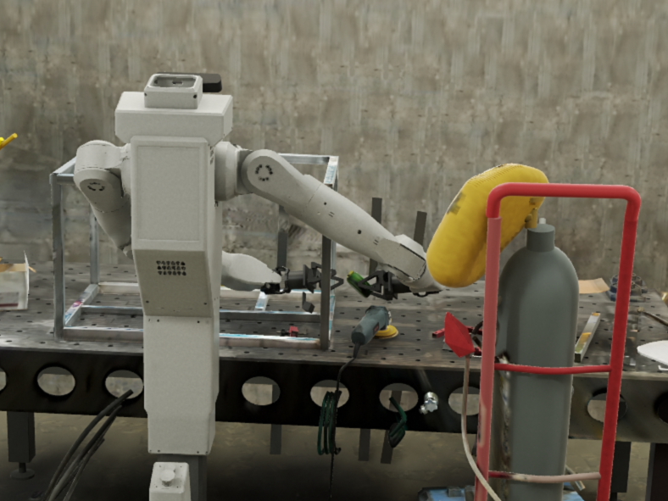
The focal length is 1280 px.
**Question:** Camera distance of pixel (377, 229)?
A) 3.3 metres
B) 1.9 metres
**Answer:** A) 3.3 metres

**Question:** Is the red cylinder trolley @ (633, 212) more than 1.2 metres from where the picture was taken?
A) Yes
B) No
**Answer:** A) Yes

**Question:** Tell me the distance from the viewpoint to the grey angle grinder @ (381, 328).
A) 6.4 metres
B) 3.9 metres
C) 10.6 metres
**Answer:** B) 3.9 metres

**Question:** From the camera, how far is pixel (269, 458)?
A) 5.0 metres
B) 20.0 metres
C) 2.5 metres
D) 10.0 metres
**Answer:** A) 5.0 metres

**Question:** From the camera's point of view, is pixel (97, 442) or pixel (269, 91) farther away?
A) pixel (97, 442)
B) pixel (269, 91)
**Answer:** B) pixel (269, 91)

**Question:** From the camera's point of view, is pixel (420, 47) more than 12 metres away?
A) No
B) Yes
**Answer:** A) No

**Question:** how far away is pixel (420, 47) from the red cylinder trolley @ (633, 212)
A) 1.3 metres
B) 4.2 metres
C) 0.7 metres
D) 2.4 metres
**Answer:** D) 2.4 metres

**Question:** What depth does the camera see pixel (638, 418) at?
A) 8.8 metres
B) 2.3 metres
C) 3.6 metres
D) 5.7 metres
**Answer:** C) 3.6 metres

